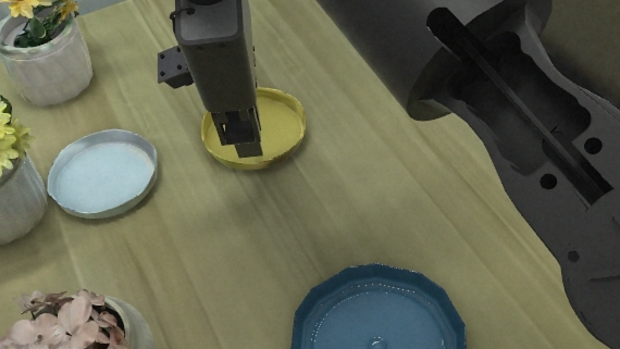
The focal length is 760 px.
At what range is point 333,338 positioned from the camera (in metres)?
0.625

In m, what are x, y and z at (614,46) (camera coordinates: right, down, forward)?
(0.274, -0.116, 0.693)

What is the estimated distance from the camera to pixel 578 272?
26.8 centimetres

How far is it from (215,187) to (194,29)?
0.898ft

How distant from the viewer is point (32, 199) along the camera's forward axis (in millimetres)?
710

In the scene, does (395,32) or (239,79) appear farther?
(239,79)

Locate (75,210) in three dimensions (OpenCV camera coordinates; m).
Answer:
(-0.222, 0.034, 0.720)

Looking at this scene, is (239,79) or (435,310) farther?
(435,310)

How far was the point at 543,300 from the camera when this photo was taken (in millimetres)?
637

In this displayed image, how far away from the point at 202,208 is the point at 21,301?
0.223 meters

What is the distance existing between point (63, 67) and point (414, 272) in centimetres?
43.6

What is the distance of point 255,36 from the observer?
2.935 ft

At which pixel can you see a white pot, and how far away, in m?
(36,33), 0.789 m

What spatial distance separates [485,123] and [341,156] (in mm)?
455

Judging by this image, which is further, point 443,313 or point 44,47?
point 44,47

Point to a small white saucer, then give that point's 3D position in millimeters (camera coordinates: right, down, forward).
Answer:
[119, 183], at (-190, 9, 756)

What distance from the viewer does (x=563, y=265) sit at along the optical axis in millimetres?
271

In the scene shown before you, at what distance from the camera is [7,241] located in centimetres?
71.6

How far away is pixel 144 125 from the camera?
0.811m
